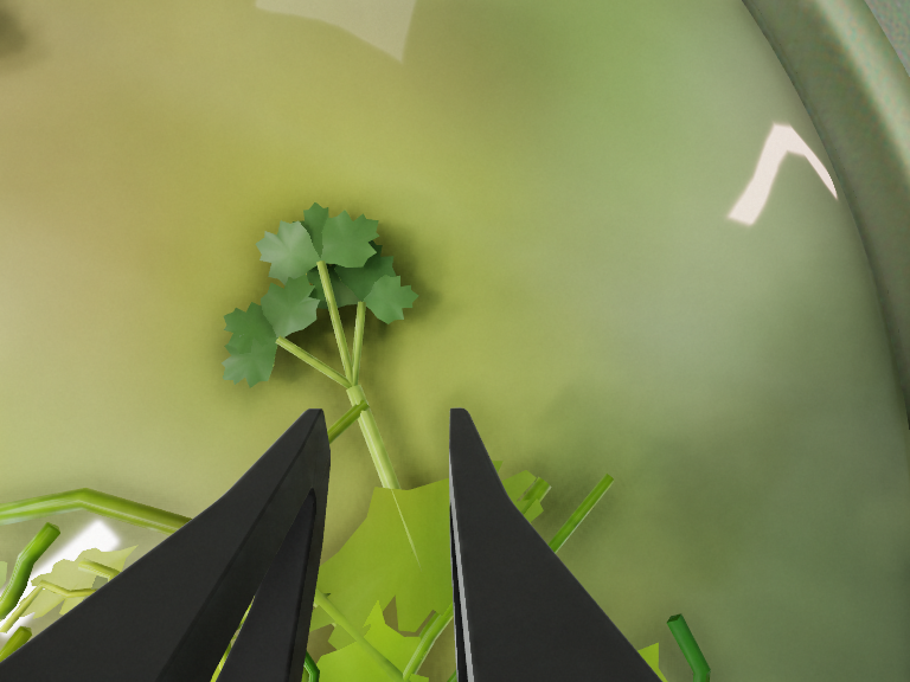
[request] How much more forward travel do the fingers need to be level with the coriander sprig?
(A) 5.0 centimetres
(B) 3.3 centimetres
[reply] A
[request] How much more forward travel do the fingers need to be level with pixel (29, 518)? [centimetres]
[reply] 0.6 centimetres
[request] How much more forward travel do the fingers need to be level with pixel (905, 232)?
(A) 8.3 centimetres
(B) 5.2 centimetres
[reply] B
